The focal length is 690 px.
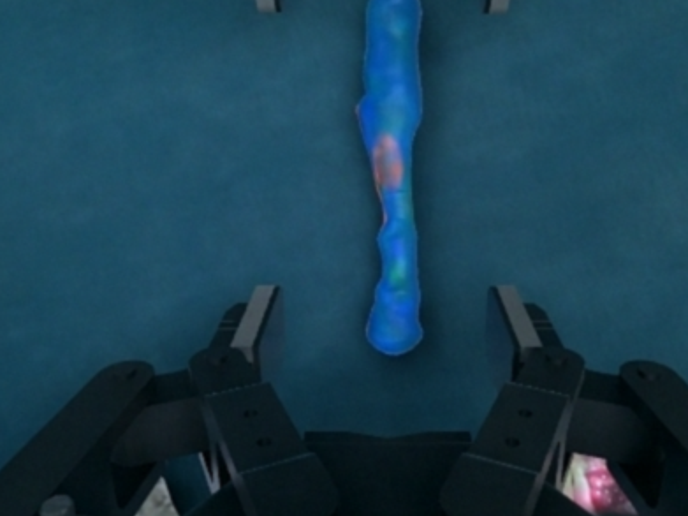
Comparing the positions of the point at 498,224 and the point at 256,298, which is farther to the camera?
the point at 498,224

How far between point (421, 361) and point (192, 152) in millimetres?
110

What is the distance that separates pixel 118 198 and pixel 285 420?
0.15 metres

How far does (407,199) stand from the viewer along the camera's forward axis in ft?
0.77

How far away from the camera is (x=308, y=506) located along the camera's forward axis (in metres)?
0.10

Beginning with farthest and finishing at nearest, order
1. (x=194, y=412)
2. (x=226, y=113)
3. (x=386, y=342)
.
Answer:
(x=226, y=113)
(x=386, y=342)
(x=194, y=412)

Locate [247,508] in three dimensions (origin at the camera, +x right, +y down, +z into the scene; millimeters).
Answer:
(-14, 38, 106)

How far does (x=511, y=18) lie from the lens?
247 millimetres

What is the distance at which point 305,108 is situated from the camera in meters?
0.25

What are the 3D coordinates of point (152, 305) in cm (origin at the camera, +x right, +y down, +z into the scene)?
(-6.7, 1.7, 24.7)

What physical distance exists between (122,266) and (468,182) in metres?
0.13

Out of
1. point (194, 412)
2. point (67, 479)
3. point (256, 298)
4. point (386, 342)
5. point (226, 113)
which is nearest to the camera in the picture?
point (67, 479)

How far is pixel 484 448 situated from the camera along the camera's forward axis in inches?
4.47

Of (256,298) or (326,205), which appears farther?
(326,205)

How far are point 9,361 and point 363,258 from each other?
0.13m

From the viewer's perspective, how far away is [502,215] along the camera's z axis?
0.24 metres

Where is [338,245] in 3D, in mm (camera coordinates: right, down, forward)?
(-2, -4, 245)

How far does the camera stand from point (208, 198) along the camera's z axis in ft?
0.82

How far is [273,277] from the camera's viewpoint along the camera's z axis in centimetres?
24.5

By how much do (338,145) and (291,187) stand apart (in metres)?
0.02

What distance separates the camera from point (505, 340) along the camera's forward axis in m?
0.17

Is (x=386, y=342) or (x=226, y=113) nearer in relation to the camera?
(x=386, y=342)

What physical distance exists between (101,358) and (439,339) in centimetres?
11.8
